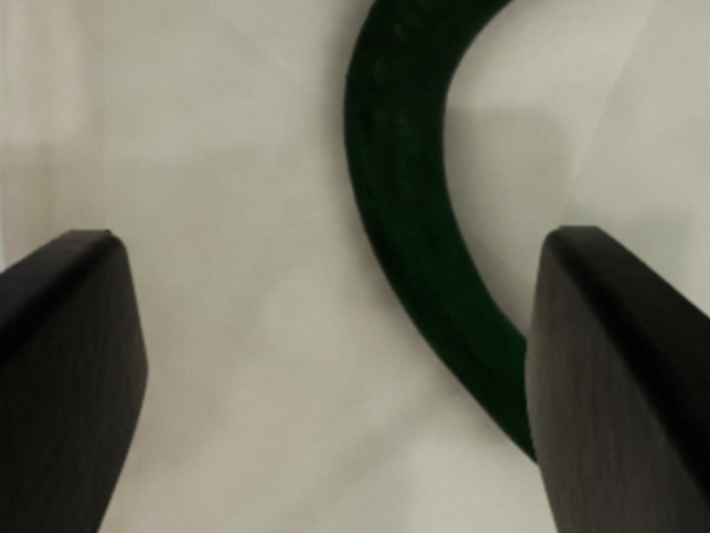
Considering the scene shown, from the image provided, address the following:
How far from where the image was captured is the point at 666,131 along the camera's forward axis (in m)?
0.14

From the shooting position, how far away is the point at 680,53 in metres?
0.13

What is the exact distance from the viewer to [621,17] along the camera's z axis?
0.430 ft

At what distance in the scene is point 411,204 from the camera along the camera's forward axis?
13.6 centimetres

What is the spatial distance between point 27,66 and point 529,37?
8.1 centimetres

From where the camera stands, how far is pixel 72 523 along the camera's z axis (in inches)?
3.02

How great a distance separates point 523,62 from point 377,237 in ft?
0.13

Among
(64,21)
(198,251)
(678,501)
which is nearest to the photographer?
(678,501)

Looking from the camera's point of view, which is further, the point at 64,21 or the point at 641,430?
the point at 64,21

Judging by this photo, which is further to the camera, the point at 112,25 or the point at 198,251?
the point at 198,251

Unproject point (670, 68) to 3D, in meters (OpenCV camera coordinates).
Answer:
(0.056, -0.035, 0.135)

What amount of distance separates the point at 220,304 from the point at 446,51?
0.06m

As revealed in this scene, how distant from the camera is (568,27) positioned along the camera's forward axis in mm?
133

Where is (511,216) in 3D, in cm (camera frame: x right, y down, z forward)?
(3.0, -1.0, 14.9)

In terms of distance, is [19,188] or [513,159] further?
[513,159]

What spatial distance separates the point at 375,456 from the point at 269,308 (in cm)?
3.6

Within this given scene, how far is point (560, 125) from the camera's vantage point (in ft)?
0.47

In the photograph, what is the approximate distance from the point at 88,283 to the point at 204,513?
0.265 feet

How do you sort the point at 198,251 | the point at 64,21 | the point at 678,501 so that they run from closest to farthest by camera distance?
the point at 678,501
the point at 64,21
the point at 198,251

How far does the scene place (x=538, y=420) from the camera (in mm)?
87

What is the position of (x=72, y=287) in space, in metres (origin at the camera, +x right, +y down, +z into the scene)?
(-0.026, 0.002, 0.074)

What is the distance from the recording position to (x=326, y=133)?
0.14 m
